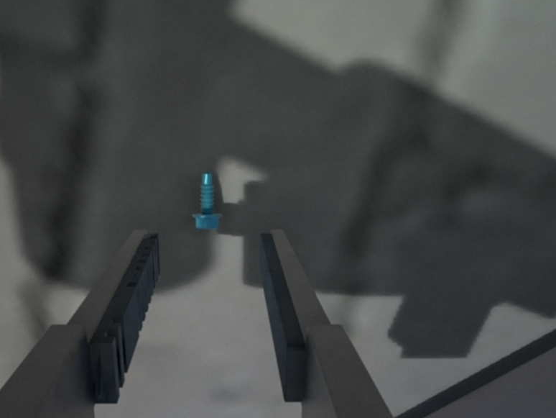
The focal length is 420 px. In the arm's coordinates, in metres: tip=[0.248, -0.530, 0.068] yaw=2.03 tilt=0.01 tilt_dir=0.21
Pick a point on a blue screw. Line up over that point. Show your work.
Blue screw: at (207, 210)
Where the gripper would land: (211, 220)
Gap right in the image ≈ -0.002 m
Gap up in the image ≈ 0.003 m
Image right, in the arm's axes = (cos(yaw), sin(yaw)) = (cos(2.03), sin(2.03)) = (-0.443, 0.896)
Image up, in the arm's axes = (-sin(yaw), cos(yaw)) = (-0.896, -0.443)
Move = gap right × image right + gap up × image up = -0.002 × (-0.443, 0.896) + 0.003 × (-0.896, -0.443) = (-0.002, -0.003) m
Goal = tip + move = (0.248, -0.530) + (-0.002, -0.003) = (0.246, -0.533) m
Distance to move = √((-0.002)² + (-0.003)²) = 0.004 m
Lined up to begin with (within 0.02 m)? 0.004 < 0.02, so yes
